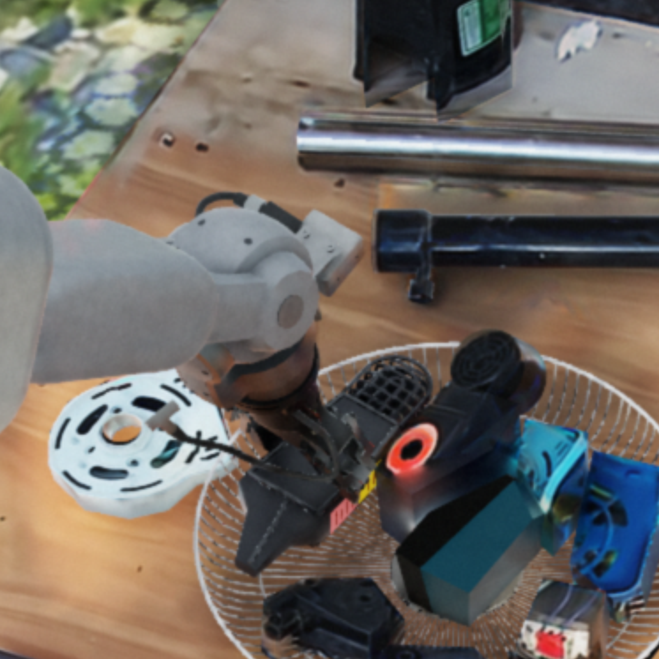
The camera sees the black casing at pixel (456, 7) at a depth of 9 feet.
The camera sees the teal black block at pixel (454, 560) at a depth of 8 feet.
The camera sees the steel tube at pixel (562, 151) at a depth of 9 feet.
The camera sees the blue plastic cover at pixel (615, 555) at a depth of 8 feet.
